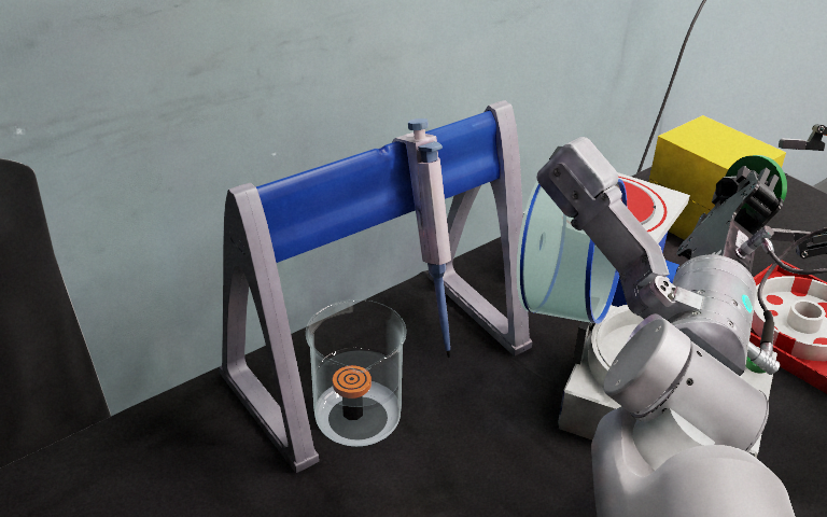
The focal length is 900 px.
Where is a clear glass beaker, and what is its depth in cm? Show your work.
Pixel: (354, 407)
Edges: (355, 299), (355, 445)
Apparent span = 445 - 299 = 146 px
Physical span ~ 14.2 cm
Depth = focal length * physical span / apparent span = 900 * 14.2 / 146 = 87.5 cm
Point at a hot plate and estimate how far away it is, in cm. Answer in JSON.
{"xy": [671, 210], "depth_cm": 106.0}
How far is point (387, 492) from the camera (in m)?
0.838
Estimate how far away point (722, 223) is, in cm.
67.8
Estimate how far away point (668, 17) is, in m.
1.694
